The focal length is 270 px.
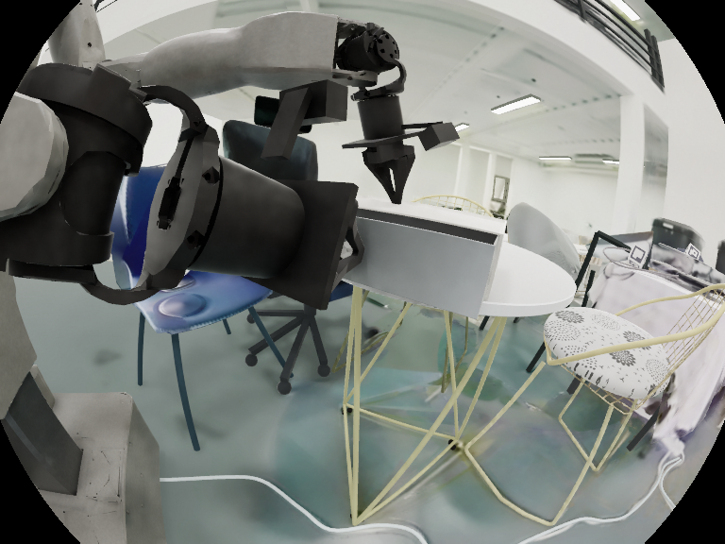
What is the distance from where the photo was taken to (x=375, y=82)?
0.921 feet

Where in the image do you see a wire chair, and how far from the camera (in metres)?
[603, 349], 0.329 metres

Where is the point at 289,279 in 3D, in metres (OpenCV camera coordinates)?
(-0.039, 0.004, 0.142)

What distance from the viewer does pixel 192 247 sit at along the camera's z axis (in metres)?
0.090

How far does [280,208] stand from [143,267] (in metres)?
0.071

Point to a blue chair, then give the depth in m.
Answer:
[172, 306], 0.623 m

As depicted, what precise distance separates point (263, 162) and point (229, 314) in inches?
25.79

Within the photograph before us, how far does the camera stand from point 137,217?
2.291 feet

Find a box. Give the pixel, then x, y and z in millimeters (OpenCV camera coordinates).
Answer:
[454,255], at (70, -13, 198)

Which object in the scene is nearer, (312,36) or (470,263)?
(470,263)

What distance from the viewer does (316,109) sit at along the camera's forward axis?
0.140m

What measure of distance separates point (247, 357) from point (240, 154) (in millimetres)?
809

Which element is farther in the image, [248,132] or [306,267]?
[248,132]

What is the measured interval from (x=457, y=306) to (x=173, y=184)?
207 millimetres

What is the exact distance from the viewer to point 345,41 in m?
0.252

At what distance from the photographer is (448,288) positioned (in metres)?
0.206

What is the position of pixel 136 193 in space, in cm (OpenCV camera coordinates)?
(-79.1, -27.6, 68.2)

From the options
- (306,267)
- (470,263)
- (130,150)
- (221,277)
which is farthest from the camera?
(221,277)

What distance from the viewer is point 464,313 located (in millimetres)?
203

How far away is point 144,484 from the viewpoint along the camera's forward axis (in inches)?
12.40
